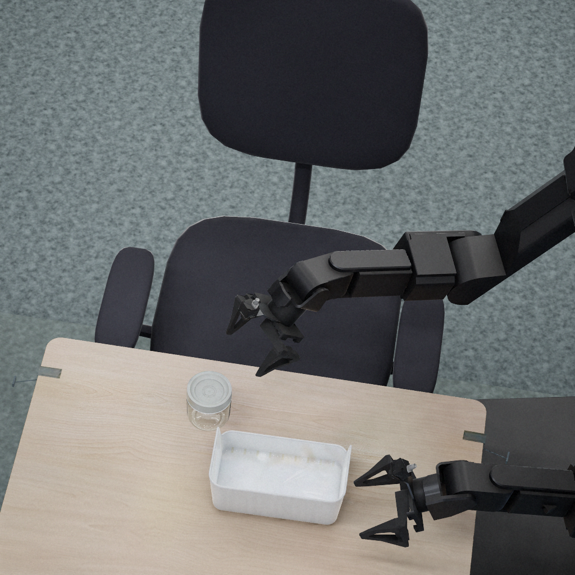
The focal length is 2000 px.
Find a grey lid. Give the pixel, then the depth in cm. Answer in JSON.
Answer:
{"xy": [202, 397], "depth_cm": 349.5}

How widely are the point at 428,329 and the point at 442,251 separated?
271 millimetres

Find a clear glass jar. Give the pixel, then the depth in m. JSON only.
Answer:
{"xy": [207, 424], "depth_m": 3.516}

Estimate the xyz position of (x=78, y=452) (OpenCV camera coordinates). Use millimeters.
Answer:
(-367, 290, 3504)

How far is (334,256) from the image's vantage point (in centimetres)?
345.5

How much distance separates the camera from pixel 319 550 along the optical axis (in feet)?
11.179

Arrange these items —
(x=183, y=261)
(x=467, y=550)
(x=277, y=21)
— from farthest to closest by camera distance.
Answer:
(x=183, y=261) → (x=277, y=21) → (x=467, y=550)

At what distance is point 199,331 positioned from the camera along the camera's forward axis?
152.75 inches

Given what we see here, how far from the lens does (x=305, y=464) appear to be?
3.511 meters

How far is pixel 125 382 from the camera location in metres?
3.603

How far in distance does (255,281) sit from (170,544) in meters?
0.733

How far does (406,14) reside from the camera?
3.679m

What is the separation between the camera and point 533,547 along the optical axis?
12.579ft

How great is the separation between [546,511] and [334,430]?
445 millimetres

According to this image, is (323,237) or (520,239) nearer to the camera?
(520,239)

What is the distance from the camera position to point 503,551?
3825 mm

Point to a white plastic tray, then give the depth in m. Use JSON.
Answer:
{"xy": [257, 480], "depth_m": 3.484}

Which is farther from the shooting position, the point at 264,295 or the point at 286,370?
the point at 286,370

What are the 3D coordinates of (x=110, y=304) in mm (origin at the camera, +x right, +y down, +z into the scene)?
(-332, 32, 3752)

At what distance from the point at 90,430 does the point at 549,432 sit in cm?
99.3
